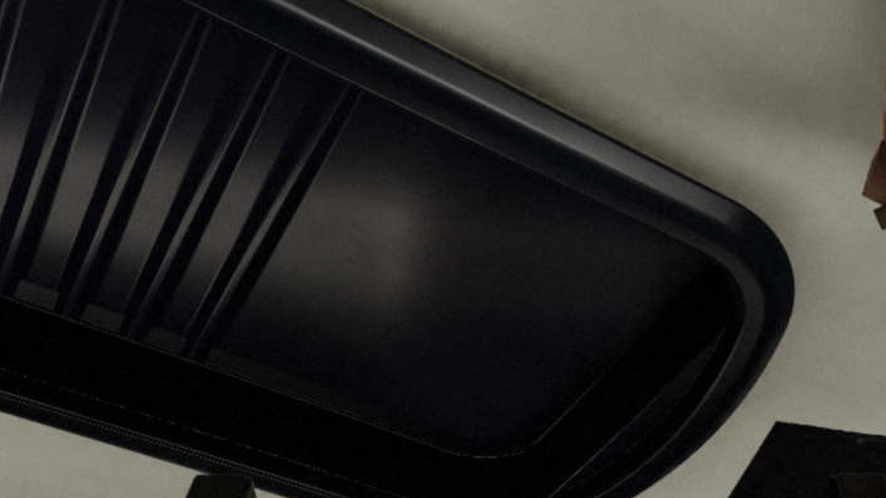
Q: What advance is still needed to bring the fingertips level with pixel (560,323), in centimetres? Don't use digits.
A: fourteen centimetres
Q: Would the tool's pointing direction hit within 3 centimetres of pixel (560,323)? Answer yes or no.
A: no
